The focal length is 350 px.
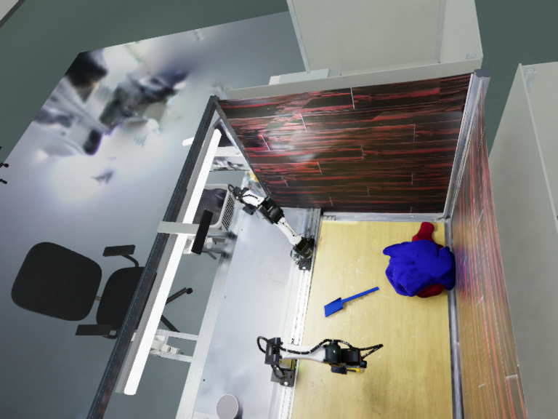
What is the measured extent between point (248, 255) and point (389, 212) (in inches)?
35.33

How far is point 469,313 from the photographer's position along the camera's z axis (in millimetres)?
1237

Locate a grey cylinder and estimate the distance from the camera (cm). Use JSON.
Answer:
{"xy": [230, 401], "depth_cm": 169.2}

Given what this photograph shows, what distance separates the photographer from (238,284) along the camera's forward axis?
6.821 feet

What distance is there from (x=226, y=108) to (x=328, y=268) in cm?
102.8

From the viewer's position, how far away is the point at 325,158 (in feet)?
5.65

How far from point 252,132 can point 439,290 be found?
1.18 meters

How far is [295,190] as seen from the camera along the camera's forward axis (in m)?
2.04

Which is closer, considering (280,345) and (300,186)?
(280,345)

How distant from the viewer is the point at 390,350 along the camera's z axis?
1.67 meters

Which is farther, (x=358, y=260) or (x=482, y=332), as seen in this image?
(x=358, y=260)

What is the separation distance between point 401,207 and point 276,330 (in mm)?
988

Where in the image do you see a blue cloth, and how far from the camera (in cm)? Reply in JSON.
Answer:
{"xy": [408, 278], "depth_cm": 167.9}

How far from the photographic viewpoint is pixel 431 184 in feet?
5.75

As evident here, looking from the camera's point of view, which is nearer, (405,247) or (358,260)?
(405,247)

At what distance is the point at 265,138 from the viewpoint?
65.76 inches

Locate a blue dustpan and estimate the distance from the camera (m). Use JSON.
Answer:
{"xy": [334, 308], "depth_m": 1.840}

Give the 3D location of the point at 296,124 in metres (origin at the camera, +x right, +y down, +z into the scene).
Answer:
(0.080, -0.379, 1.551)

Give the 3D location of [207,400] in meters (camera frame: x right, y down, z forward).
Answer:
(-0.370, 0.987, 1.791)

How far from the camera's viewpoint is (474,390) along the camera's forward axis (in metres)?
1.17
